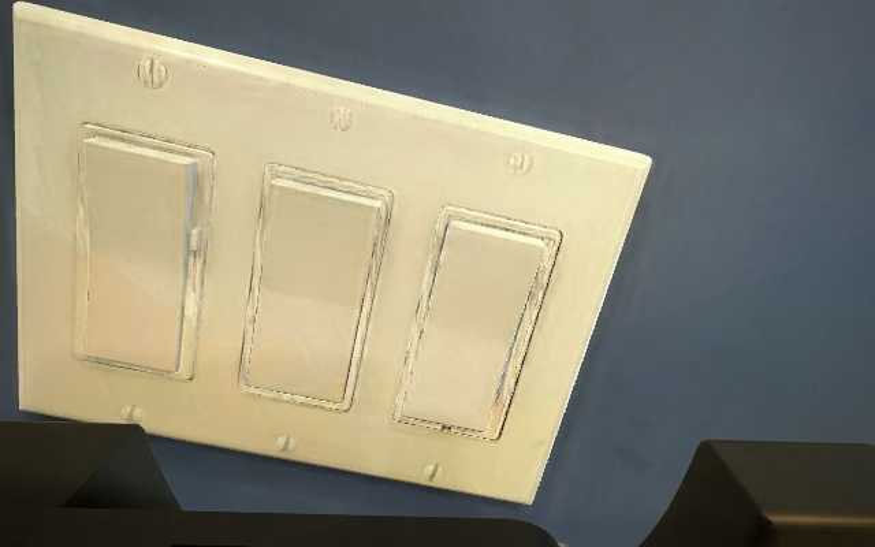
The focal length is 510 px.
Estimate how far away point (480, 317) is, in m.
0.141
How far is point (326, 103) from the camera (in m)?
0.126
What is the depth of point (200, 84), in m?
0.124
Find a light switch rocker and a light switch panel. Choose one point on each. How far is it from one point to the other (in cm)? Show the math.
Light switch rocker: pixel (301, 218), depth: about 13.0 cm
Light switch panel: pixel (141, 96), depth: about 12.5 cm
Offset across the image: about 4.8 cm
Depth offset = 13.0 - 12.5 = 0.5 cm
Distance = sqrt(offset across the image^2 + depth offset^2) = sqrt(4.8^2 + 0.5^2) = 4.8 cm
